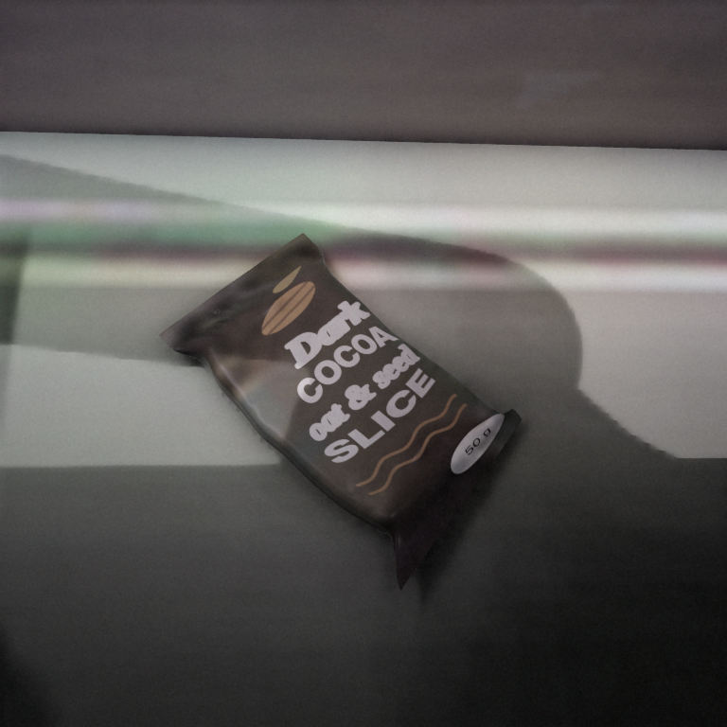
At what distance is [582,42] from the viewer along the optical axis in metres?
0.277

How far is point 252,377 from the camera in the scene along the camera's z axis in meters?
0.234

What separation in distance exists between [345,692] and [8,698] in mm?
97

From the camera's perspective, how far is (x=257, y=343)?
24.2cm

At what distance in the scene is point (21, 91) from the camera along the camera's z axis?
28.6 centimetres

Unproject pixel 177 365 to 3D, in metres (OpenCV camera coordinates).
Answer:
(-0.070, 0.001, 0.250)

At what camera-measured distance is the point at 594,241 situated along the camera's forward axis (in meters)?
0.295

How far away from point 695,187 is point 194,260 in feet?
0.769

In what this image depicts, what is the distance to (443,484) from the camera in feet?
0.723

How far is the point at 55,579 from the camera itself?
209 millimetres

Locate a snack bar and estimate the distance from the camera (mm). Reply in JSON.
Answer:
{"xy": [427, 428], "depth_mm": 228}

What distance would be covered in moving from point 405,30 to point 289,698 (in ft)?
0.811

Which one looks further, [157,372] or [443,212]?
[443,212]

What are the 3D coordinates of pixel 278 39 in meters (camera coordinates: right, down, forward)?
(-0.034, -0.131, 0.270)

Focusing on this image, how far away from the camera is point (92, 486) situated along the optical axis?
225mm

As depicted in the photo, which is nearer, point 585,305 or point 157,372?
point 157,372

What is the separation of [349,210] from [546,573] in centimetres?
16.9

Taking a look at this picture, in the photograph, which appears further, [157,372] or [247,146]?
[247,146]
